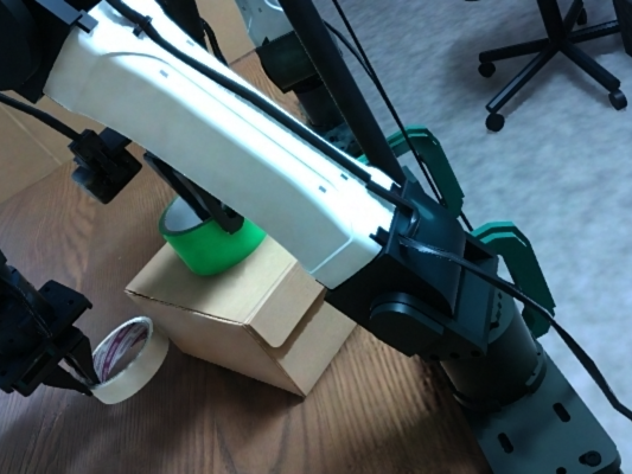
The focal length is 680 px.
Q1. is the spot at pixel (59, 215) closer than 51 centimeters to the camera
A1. no

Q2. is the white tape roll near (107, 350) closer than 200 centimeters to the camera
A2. yes

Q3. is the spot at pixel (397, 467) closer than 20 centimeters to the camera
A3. no

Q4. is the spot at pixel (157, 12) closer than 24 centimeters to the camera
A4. no

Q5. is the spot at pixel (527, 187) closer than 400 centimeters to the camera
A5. yes

